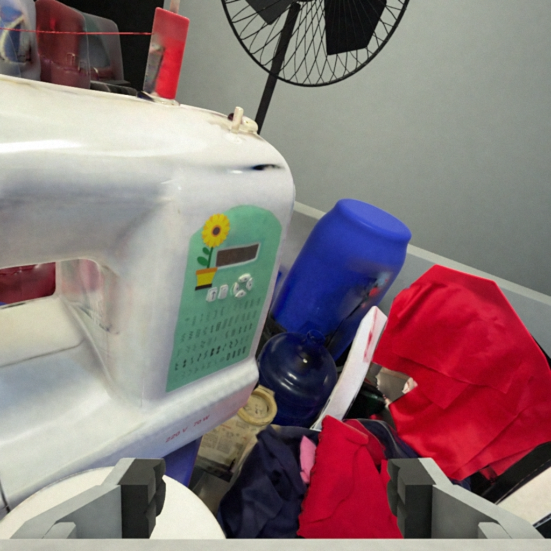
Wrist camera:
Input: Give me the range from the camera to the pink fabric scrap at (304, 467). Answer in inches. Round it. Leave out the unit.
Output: 27
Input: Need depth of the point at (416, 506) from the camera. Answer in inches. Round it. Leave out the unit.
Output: 4
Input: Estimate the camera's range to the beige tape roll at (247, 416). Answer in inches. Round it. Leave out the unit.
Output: 34
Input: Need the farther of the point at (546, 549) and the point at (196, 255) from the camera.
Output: point at (196, 255)
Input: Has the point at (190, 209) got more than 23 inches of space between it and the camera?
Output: No.
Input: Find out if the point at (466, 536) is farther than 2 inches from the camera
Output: Yes.
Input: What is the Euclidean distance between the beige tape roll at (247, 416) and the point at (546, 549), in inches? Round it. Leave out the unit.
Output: 33
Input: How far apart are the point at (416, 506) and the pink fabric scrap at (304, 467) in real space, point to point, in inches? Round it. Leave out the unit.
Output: 25
